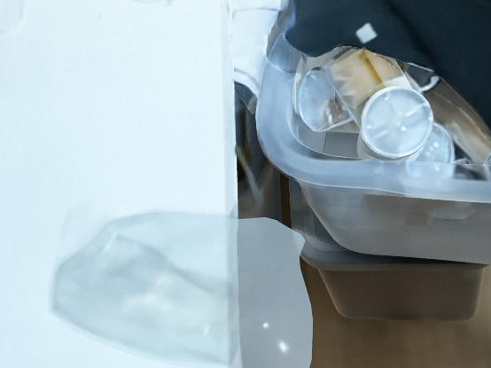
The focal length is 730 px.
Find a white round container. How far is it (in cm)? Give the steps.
Location: (392, 110)
Edges: (390, 162), (402, 86)
Size in pixels = sqrt((402 - 390)**2 + (162 - 86)**2) = 77 px
Actual size ~ 6.5 cm
Distance = focal length * actual size / size in pixels = 730 * 6.5 / 77 = 61.6 cm
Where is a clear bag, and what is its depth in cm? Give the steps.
Location: (139, 270)
Edges: (180, 366), (188, 213)
Size in pixels = sqrt((188 - 180)**2 + (366 - 213)**2) = 153 px
Actual size ~ 11.5 cm
Distance = focal length * actual size / size in pixels = 730 * 11.5 / 153 = 54.9 cm
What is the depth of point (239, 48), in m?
0.704
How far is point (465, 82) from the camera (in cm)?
61.0
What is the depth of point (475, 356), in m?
1.142
